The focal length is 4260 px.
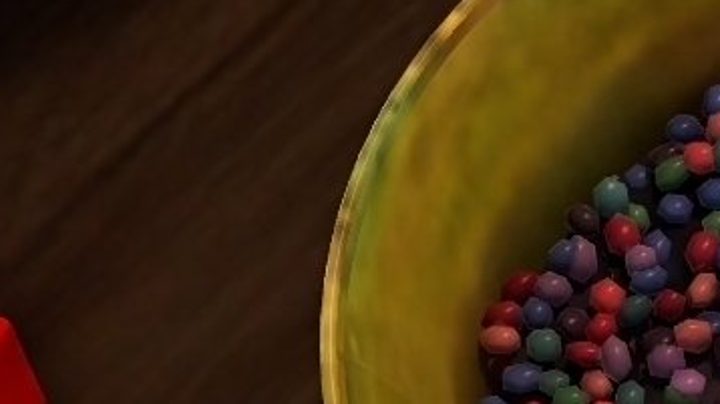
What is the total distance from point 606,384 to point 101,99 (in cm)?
12.3

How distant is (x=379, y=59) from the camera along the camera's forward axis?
75.2 cm

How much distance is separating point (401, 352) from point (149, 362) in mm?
73

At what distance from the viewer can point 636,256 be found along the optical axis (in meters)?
0.688

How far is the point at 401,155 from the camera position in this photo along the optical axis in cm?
67.2

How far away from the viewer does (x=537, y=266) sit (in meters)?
0.701

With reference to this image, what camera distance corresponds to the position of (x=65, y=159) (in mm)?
751

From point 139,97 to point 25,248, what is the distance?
3.5 cm

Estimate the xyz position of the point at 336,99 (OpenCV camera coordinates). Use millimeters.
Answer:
(-4, -18, 749)

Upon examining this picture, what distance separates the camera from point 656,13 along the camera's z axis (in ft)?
2.287

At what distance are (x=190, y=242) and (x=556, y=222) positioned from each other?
0.236 ft

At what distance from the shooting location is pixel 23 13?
766 millimetres

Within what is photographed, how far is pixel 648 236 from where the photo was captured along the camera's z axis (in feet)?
2.279

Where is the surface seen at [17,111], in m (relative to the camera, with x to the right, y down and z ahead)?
(-0.061, -0.016, 0.757)

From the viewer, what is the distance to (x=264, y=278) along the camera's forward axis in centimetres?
73.4

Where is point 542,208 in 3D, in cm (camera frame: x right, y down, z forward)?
(3.0, 0.1, 69.9)

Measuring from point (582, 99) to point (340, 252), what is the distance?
60mm
